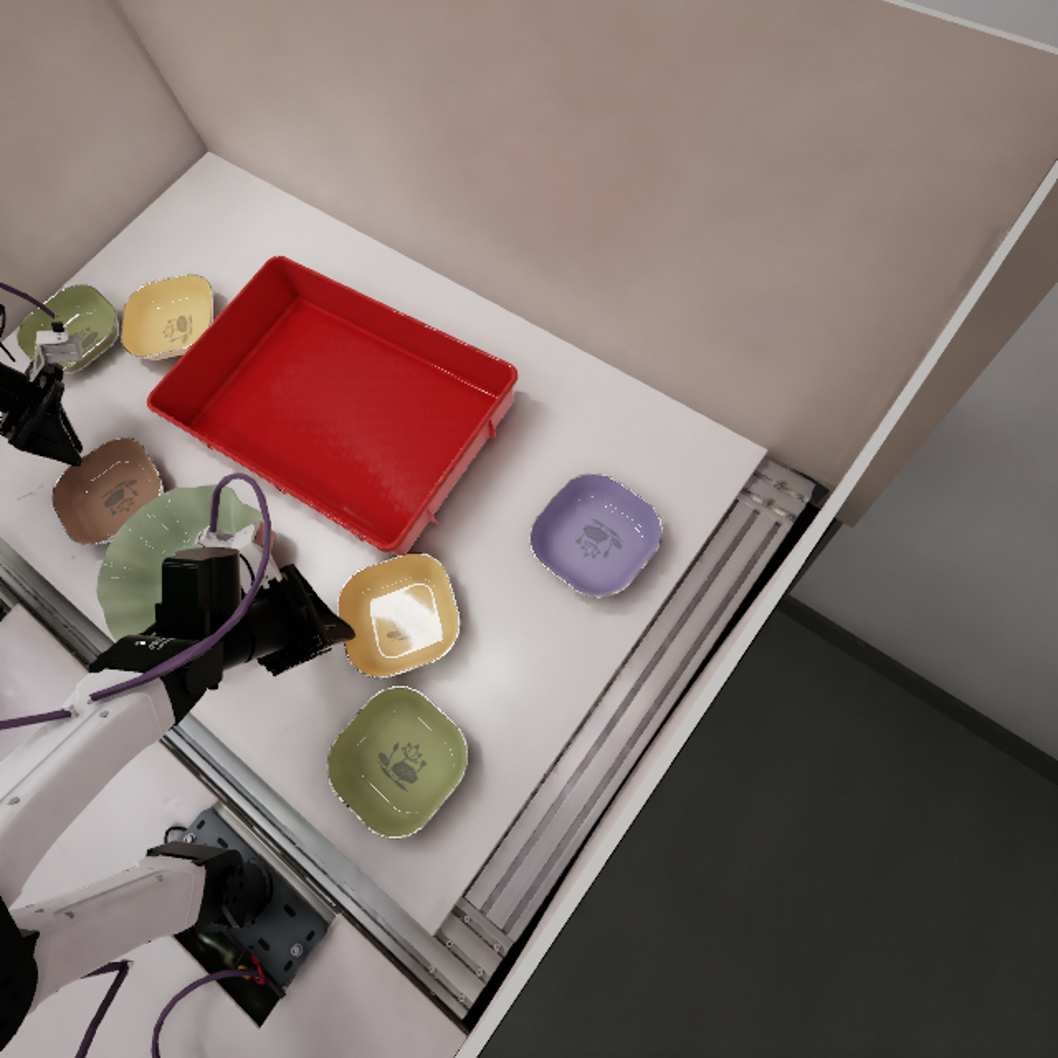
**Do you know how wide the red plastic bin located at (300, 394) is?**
Approximately 29.5 cm.

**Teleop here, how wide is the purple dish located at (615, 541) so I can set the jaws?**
14.2 cm, roughly.

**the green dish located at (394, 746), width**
Best guess: 14.4 cm.

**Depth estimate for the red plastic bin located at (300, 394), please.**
Its depth is about 102.7 cm.

